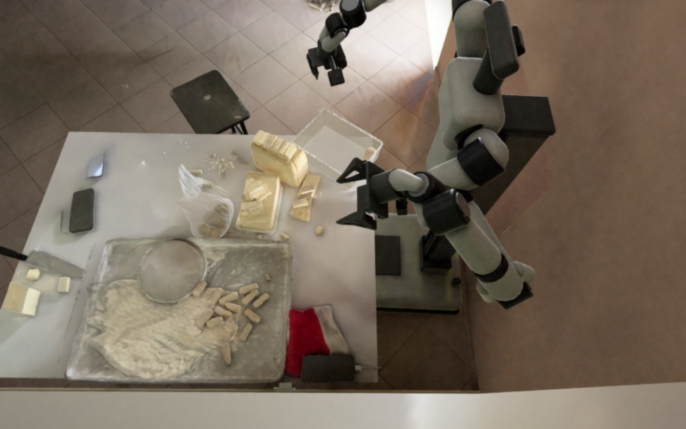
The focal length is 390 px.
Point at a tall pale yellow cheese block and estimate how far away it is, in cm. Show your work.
Position in the image: (295, 177)
Edges: (250, 144), (306, 172)
Size in pixels = √((306 - 250)² + (172 - 144)²) = 63 px
Actual size ≈ 21.1 cm
Distance = focal length · actual size / size in pixels = 390 · 21.1 / 63 = 130.6 cm
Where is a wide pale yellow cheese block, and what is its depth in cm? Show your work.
Position in the image: (252, 221)
Edges: (254, 229), (264, 172)
Size in pixels = √((264 - 254)² + (229 - 172)²) = 58 px
Actual size ≈ 19.4 cm
Distance = focal length · actual size / size in pixels = 390 · 19.4 / 58 = 130.4 cm
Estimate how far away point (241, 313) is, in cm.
118.2
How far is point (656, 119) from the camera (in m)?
0.80
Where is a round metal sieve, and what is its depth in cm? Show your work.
Position in the image: (182, 273)
Edges: (141, 260), (167, 302)
Size in pixels = √((167 - 141)² + (302 - 260)²) = 49 px
Actual size ≈ 15.5 cm
Distance = focal length · actual size / size in pixels = 390 · 15.5 / 49 = 123.4 cm
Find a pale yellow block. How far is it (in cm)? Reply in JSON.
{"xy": [13, 301], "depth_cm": 109.5}
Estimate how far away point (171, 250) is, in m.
1.23
